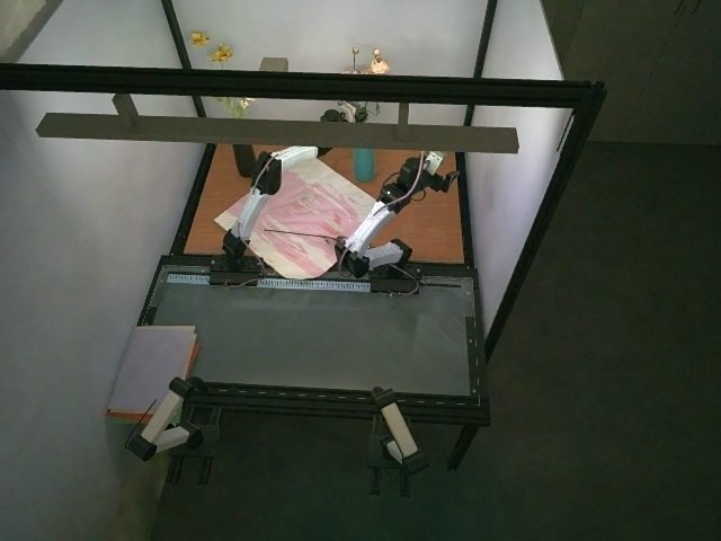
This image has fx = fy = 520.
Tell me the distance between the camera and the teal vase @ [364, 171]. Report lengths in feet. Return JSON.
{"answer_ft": 7.3}

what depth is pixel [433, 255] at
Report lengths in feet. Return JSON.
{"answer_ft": 6.7}

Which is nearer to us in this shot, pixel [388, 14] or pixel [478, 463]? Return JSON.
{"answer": "pixel [388, 14]"}

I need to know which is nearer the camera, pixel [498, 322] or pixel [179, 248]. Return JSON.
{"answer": "pixel [498, 322]"}

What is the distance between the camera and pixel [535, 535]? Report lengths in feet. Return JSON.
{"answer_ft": 7.0}

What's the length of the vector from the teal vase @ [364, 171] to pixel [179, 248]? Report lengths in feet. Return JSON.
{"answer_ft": 2.7}

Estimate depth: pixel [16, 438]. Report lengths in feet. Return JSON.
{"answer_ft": 4.1}

